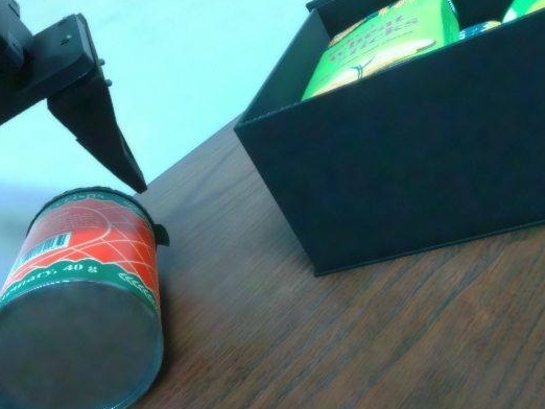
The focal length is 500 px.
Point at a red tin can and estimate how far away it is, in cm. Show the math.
Position in the image: (52, 342)
Edge pixels: (7, 279), (163, 351)
Span in the image = √((163 - 7)² + (351 - 279)²) = 172 px
Real span ≈ 6.8 cm
Distance = focal length × real span / span in the image = 500 × 6.8 / 172 = 19.8 cm
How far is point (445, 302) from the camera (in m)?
0.177
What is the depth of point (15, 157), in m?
0.414
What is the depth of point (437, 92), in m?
0.166
